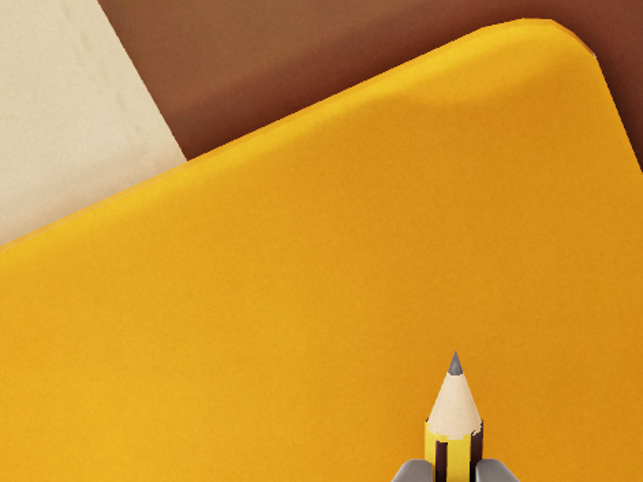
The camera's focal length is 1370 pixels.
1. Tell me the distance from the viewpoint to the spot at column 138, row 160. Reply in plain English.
The spot at column 138, row 160 sits about 229 millimetres away.
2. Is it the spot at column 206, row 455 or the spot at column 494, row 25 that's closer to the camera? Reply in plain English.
The spot at column 494, row 25 is in front.
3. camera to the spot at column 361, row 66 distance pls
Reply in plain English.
It's 221 millimetres away.
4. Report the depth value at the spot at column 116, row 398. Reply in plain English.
The depth is 245 millimetres.
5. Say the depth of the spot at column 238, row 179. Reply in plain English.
I'd estimate 225 millimetres.
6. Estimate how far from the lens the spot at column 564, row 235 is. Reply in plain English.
228 millimetres from the camera.
